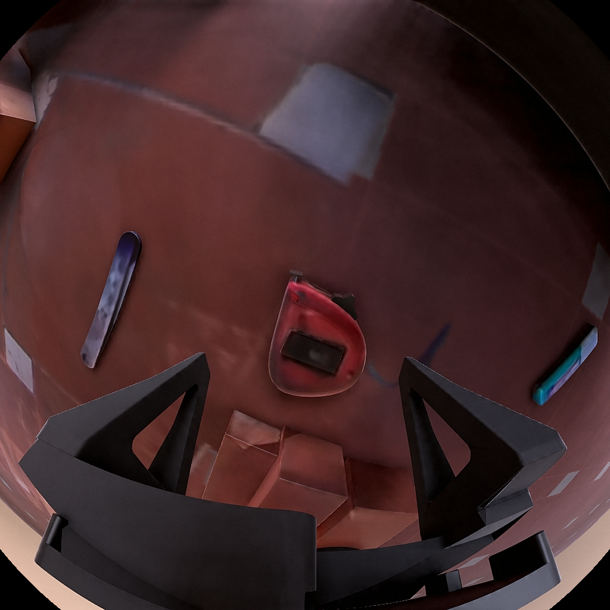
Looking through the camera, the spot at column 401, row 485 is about 19.2 cm away.
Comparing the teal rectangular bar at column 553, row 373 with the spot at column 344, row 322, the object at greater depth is the teal rectangular bar at column 553, row 373.
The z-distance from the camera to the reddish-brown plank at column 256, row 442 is 17.5 cm.
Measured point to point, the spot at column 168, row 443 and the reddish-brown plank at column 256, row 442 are 9.8 cm apart.
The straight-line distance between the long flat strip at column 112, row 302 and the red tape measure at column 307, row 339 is 15.2 cm.
